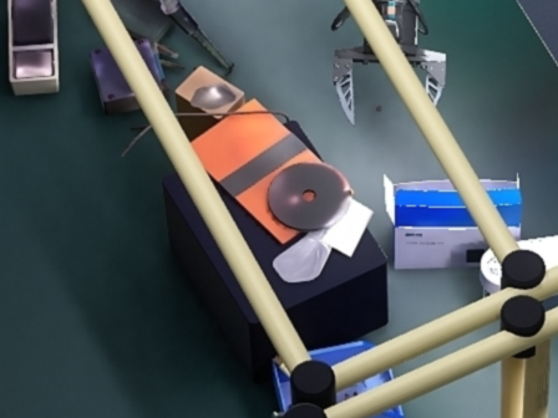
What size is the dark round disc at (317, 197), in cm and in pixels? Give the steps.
Physical span ≈ 11.2 cm
Endpoints: (266, 197), (350, 197)
Span in the image = 350 - 266 = 84 px
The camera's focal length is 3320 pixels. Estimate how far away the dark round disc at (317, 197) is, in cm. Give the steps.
Distance = focal length * physical span / span in the image = 3320 * 11.2 / 84 = 442.7 cm
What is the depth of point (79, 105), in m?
4.688
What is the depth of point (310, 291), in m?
4.327
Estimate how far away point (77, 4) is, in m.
4.793
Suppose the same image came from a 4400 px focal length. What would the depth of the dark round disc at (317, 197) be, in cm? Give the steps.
Distance = focal length * physical span / span in the image = 4400 * 11.2 / 84 = 586.7 cm
